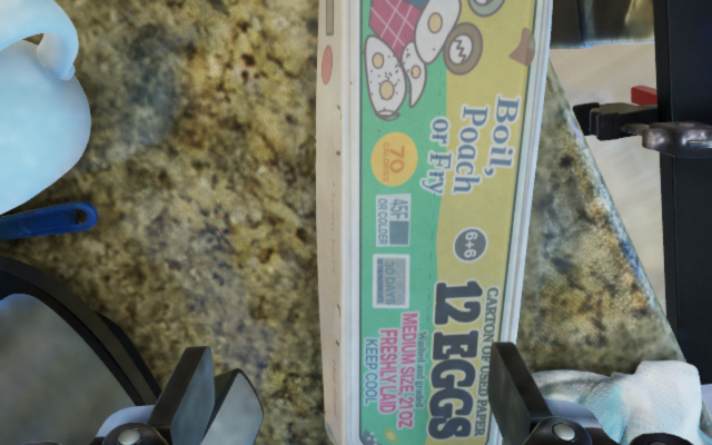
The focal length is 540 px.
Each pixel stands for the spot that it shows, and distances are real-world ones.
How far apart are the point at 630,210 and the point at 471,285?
111.9cm

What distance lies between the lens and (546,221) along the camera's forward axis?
1.042 feet

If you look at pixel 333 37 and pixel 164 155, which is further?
pixel 164 155

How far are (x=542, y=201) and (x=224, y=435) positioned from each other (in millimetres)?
211

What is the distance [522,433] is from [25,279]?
0.863 feet

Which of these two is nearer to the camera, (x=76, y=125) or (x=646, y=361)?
(x=76, y=125)

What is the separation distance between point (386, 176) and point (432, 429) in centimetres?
13.9

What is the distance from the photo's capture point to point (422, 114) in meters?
0.235

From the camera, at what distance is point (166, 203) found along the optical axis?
0.317 metres

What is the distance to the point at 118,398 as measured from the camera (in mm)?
282

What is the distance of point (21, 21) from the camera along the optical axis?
190 mm

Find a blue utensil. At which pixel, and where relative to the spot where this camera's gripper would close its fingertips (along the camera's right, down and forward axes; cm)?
(62,218), offset (-17.0, -4.3, 13.7)

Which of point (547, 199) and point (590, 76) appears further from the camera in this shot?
point (590, 76)

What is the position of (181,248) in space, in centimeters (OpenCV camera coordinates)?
(-10.4, 1.6, 32.5)

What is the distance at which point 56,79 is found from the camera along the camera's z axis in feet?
0.866

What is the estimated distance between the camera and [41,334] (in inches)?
10.23

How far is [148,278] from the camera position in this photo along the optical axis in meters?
0.331

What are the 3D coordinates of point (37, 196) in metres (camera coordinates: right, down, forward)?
(-0.186, -0.015, 0.317)
